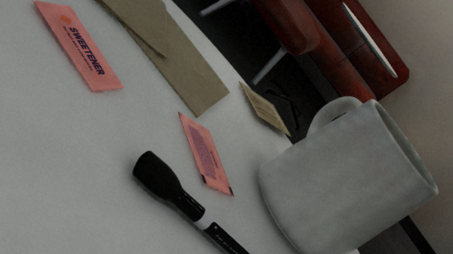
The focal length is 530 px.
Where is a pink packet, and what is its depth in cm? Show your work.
Pixel: (97, 79)
Edge pixels: (51, 3), (108, 89)
Size in the image = sqrt((108 - 51)^2 + (89 - 3)^2) = 103 px
Actual size ≈ 6.2 cm
Distance from the camera = focal length * actual size / size in the image = 530 * 6.2 / 103 = 31.9 cm
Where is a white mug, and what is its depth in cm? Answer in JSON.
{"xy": [301, 190], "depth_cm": 38.7}
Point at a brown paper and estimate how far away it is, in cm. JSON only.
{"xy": [190, 70], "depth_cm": 43.9}
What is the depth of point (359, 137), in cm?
37.3
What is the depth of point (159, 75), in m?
0.388
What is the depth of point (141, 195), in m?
0.277
